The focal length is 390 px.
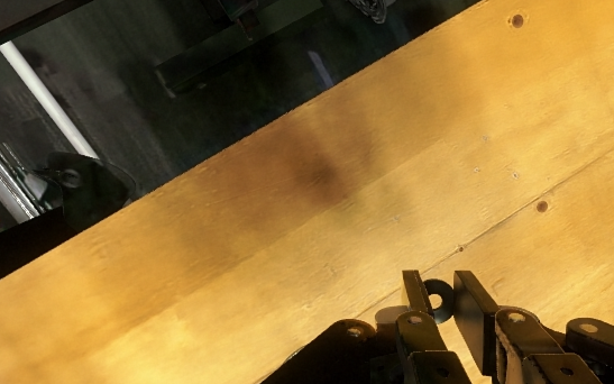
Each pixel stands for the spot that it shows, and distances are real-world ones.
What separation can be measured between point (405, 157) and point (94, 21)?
1.042 meters

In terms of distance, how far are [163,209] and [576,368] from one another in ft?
0.730

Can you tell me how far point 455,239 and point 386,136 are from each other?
0.294 feet

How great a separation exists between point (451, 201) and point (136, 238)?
204 mm

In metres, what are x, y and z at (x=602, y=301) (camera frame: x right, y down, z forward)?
(0.234, 0.087, 0.284)

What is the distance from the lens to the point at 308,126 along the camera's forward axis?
243mm

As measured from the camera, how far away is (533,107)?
9.89 inches

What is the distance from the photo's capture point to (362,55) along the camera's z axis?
42.01 inches

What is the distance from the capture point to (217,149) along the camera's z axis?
108.9 cm

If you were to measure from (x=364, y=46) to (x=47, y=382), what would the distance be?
1.012 m

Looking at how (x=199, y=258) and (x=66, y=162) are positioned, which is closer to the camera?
(x=199, y=258)

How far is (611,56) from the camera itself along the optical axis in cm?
24.9

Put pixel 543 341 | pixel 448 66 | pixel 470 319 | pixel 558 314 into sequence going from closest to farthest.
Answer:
pixel 543 341 → pixel 470 319 → pixel 448 66 → pixel 558 314

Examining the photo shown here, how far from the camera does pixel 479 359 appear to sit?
12.5 centimetres

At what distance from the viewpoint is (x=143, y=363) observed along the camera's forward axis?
0.264 m

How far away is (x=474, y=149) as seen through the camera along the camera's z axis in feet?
0.833

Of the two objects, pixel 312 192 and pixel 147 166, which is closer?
pixel 312 192

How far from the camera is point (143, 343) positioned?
0.858 ft

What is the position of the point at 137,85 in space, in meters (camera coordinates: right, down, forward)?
(-0.431, -0.278, 1.046)

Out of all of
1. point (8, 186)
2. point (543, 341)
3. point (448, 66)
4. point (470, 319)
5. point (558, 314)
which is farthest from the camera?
point (8, 186)

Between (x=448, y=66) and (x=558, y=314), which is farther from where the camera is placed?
(x=558, y=314)

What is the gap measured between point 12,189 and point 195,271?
0.973m

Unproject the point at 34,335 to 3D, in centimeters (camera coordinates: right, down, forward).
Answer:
(-16.0, 8.4, 25.5)
